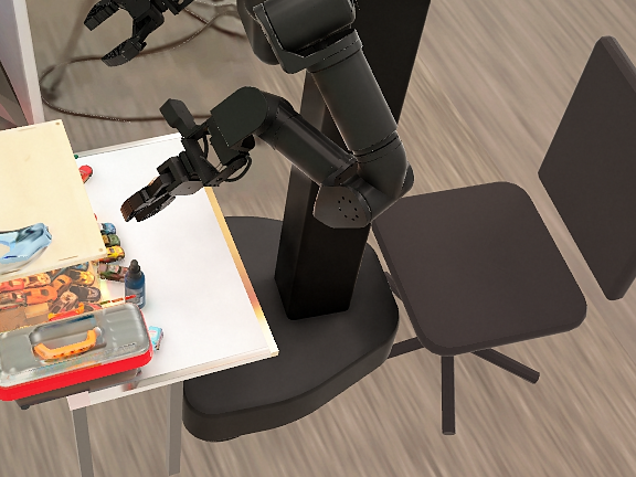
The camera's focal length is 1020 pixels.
How far back from the lens is pixel <342, 156>? Tell me briefly.
=> Maybe 1.68m.
Is pixel <369, 262> further away from the camera than pixel <346, 20>? (yes/no)
=> Yes
How much distance lies between the blue cloth at <36, 239> and pixel <342, 156>, point to point? Tell me briefly.
=> Best guess: 0.54m.
I need the actual distance from pixel <354, 66> to pixel <346, 20>, not the on-screen one. Tell me briefly.
=> Somewhere around 0.07m.
If I'm looking through this camera, how far away is the blue cloth at <36, 239>? Tell me briefly.
=> Depth: 1.72m.
what depth is pixel <65, 378> at
Answer in a sentence.
=> It's about 1.75m away.
what's the real distance pixel <316, 134> to pixel <369, 262>
Tell me briefly.
=> Roughly 1.00m.
Pixel <370, 370> and pixel <65, 378>: distance? Tell me briefly.
=> Roughly 1.03m in a straight line.
